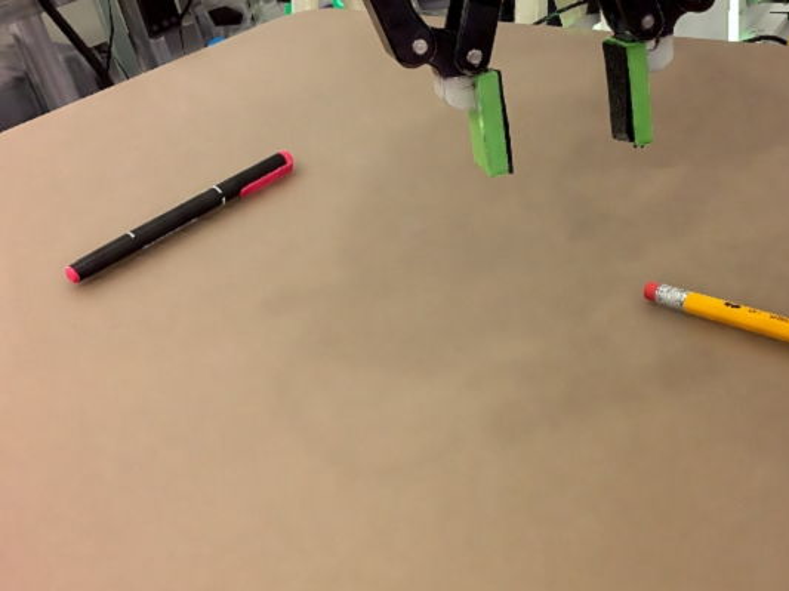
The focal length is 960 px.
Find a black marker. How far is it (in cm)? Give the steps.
Pixel: (205, 200)
Edges: (68, 277), (236, 185)
Size in the image = √((236 - 68)² + (277 - 185)²) = 192 px
Physical size ≈ 9.6 cm
Depth = focal length × physical size / size in the image = 960 × 9.6 / 192 = 48.0 cm
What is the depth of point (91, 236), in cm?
49.3
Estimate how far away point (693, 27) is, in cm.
84.2
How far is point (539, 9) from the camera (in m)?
1.070
